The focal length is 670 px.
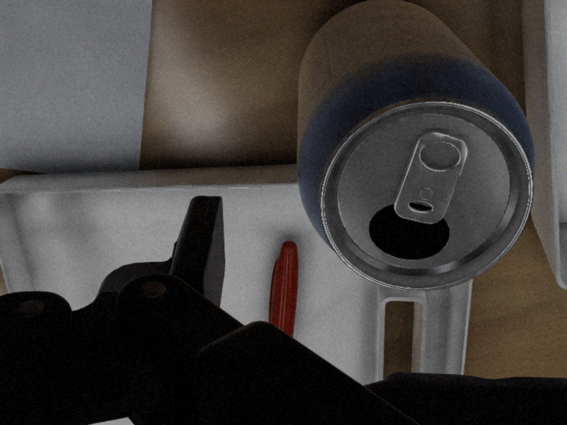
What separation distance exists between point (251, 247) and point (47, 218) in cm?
9.5

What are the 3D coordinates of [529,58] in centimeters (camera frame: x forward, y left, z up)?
(26.2, -9.6, 6.0)

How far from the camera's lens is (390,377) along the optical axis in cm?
9.8

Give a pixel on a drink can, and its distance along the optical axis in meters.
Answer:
[379, 174], 0.171 meters

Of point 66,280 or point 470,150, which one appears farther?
point 66,280

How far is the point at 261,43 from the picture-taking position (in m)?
0.274

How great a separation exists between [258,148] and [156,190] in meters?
0.049

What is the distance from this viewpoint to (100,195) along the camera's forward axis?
30.2 centimetres

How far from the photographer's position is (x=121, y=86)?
0.282 metres

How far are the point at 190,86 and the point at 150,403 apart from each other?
19.4 cm

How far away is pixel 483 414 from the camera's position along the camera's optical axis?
0.091 meters

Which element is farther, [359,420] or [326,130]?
[326,130]

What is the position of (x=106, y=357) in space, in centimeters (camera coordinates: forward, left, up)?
(10.3, 2.7, -2.2)

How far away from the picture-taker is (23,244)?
31.4 centimetres

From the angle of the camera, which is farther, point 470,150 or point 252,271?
point 252,271

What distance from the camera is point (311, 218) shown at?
18.7 cm

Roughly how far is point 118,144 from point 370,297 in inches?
5.43

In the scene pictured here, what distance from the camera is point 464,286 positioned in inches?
11.58
